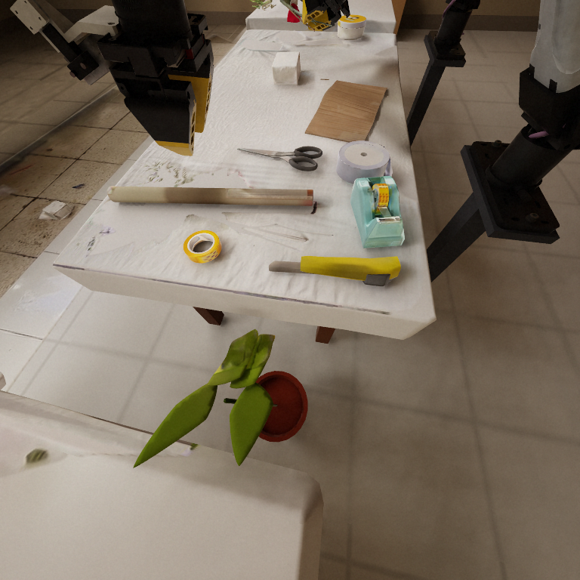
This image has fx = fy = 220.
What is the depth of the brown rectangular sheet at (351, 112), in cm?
49.1
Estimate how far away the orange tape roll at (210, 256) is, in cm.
28.7
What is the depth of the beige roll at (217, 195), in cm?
34.2
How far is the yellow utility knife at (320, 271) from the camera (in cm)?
26.7
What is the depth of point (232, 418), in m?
0.23
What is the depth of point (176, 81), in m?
0.21
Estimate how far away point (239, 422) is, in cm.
23.2
